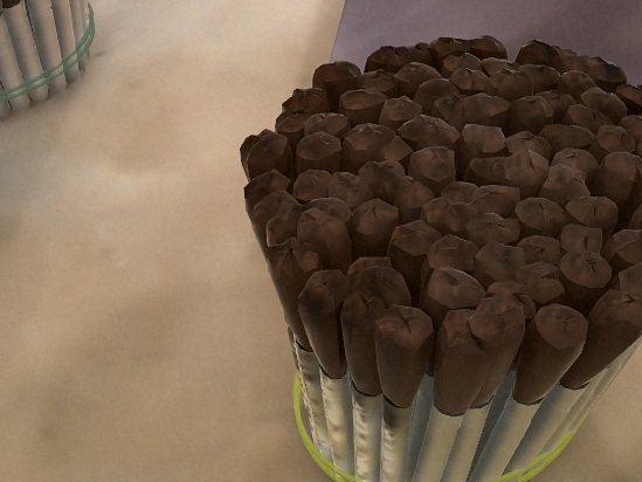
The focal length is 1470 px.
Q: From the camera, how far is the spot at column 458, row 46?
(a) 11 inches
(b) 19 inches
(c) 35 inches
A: (a)
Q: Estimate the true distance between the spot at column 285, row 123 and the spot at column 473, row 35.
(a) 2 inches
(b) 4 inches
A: (b)
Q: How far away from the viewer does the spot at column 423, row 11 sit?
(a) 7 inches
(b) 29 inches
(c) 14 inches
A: (c)
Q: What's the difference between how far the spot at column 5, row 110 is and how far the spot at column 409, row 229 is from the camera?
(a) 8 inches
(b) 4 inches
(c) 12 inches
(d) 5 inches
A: (d)
